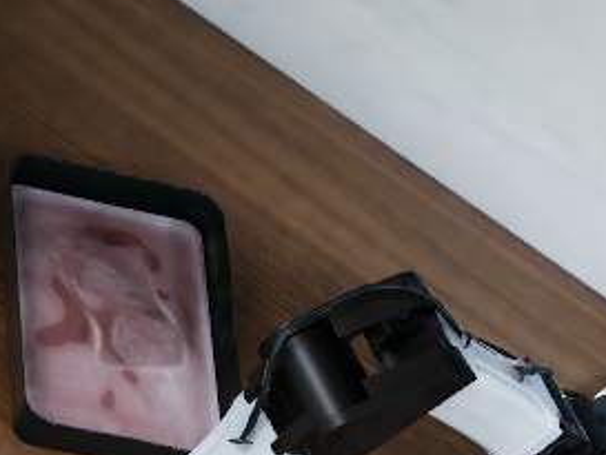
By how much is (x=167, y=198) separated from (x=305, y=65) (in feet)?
0.784

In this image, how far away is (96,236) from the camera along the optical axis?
4.215m

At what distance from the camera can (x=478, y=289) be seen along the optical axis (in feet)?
14.361

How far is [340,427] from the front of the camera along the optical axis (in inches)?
143.45

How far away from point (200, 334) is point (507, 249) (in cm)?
34.2

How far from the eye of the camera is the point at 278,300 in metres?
4.272

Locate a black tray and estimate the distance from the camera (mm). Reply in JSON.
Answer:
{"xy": [107, 351], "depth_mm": 4142}

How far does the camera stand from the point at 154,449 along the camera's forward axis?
4.064 m

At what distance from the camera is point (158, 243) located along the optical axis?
4.239 meters

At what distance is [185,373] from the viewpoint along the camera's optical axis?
416.2 cm

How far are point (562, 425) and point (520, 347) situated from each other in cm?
53.0

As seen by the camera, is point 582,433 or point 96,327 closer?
point 582,433

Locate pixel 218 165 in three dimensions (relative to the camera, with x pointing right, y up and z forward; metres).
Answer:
(-0.068, 0.050, 4.340)

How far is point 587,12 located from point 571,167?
0.157m

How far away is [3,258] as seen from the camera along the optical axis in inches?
163.74

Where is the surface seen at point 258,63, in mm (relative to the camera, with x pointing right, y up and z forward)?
(-37, 136, 4435)
